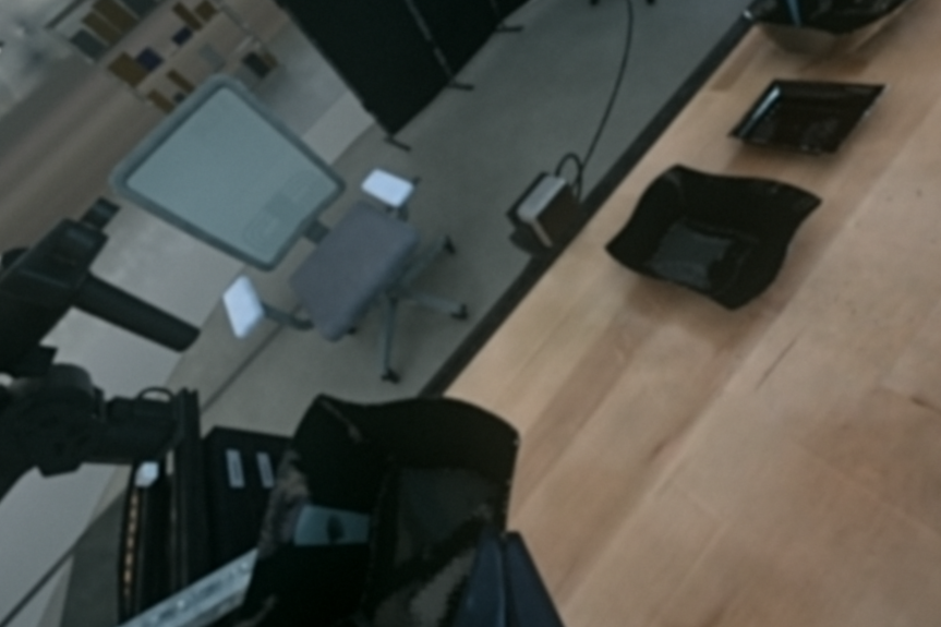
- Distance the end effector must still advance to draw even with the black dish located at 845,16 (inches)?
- 10.0 inches.
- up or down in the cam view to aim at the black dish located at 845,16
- Up.
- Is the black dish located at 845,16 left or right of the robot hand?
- Right.
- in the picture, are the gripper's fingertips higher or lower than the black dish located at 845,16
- Lower.
